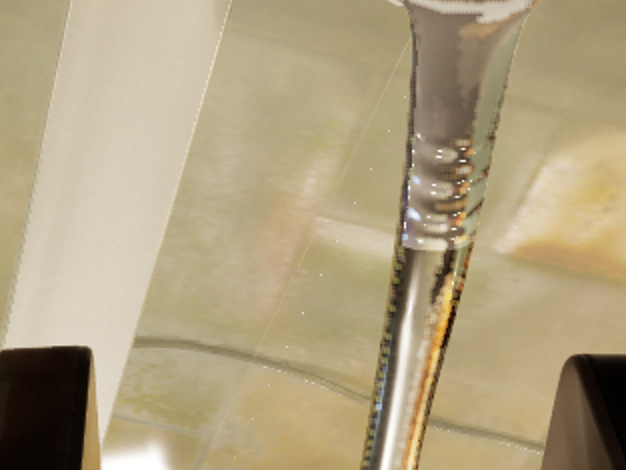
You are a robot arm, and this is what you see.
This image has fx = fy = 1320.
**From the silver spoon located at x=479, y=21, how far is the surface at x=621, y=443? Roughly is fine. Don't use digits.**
Three centimetres.

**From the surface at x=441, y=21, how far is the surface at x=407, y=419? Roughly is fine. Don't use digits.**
Four centimetres.

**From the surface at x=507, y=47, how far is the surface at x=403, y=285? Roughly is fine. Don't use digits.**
Two centimetres.

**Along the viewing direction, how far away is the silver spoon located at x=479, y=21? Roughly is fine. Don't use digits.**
Ten centimetres.

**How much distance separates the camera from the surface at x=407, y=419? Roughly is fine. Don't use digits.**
Thirteen centimetres.

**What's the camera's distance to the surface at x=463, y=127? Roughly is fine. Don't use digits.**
Ten centimetres.

